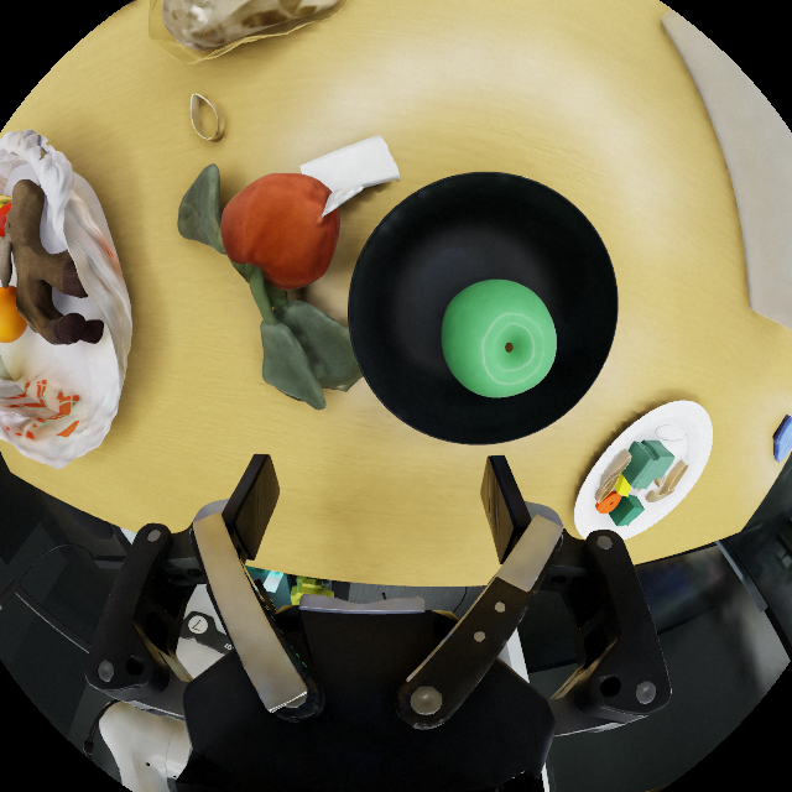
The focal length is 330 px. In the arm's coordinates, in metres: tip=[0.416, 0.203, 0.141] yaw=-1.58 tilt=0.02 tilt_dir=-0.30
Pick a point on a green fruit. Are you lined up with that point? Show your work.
Green fruit: pixel (499, 326)
Where the gripper would land: (384, 372)
Error right in the image ≈ 0.065 m
Error up in the image ≈ 0.042 m
Image right, in the arm's axes = (cos(yaw), sin(yaw)) = (cos(-1.58), sin(-1.58)) = (-0.009, -1.000)
Image up, in the arm's axes = (-sin(yaw), cos(yaw)) = (1.000, -0.009)
Move = error right × image right + error up × image up = 0.065 × (-0.009, -1.000) + 0.042 × (1.000, -0.009) = (0.041, -0.065) m
New position = tip + move = (0.416, 0.203) + (0.041, -0.065) = (0.457, 0.138) m
Length of the move = √(0.041² + (-0.065)²) = 0.077 m
Lined up (within 0.02 m)? 0.077 ≥ 0.02, so no
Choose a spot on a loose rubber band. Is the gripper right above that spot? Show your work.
Loose rubber band: pixel (220, 128)
Where the gripper would land: (384, 372)
Error right in the image ≈ -0.124 m
Error up in the image ≈ 0.190 m
Image right, in the arm's axes = (cos(yaw), sin(yaw)) = (cos(-1.58), sin(-1.58)) = (-0.009, -1.000)
Image up, in the arm's axes = (-sin(yaw), cos(yaw)) = (1.000, -0.009)
Move = error right × image right + error up × image up = -0.124 × (-0.009, -1.000) + 0.190 × (1.000, -0.009) = (0.191, 0.122) m
New position = tip + move = (0.416, 0.203) + (0.191, 0.122) = (0.607, 0.325) m
Length of the move = √(0.191² + 0.122²) = 0.227 m
Lined up (within 0.02 m)? 0.227 ≥ 0.02, so no
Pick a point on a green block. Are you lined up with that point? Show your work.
Green block: pixel (630, 503)
Where the gripper would land: (384, 372)
Error right in the image ≈ 0.299 m
Error up in the image ≈ -0.177 m
Image right, in the arm's axes = (cos(yaw), sin(yaw)) = (cos(-1.58), sin(-1.58)) = (-0.009, -1.000)
Image up, in the arm's axes = (-sin(yaw), cos(yaw)) = (1.000, -0.009)
Move = error right × image right + error up × image up = 0.299 × (-0.009, -1.000) + (-0.177) × (1.000, -0.009) = (-0.180, -0.297) m
New position = tip + move = (0.416, 0.203) + (-0.180, -0.297) = (0.236, -0.094) m
Length of the move = √((-0.180)² + (-0.297)²) = 0.347 m
Lined up (within 0.02 m)? 0.347 ≥ 0.02, so no
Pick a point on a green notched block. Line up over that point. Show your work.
Green notched block: pixel (645, 469)
Where the gripper would land: (384, 372)
Error right in the image ≈ 0.275 m
Error up in the image ≈ -0.109 m
Image right, in the arm's axes = (cos(yaw), sin(yaw)) = (cos(-1.58), sin(-1.58)) = (-0.009, -1.000)
Image up, in the arm's axes = (-sin(yaw), cos(yaw)) = (1.000, -0.009)
Move = error right × image right + error up × image up = 0.275 × (-0.009, -1.000) + (-0.109) × (1.000, -0.009) = (-0.111, -0.274) m
New position = tip + move = (0.416, 0.203) + (-0.111, -0.274) = (0.305, -0.071) m
Length of the move = √((-0.111)² + (-0.274)²) = 0.296 m
Already lined up (within 0.02 m)? 0.296 ≥ 0.02, so no
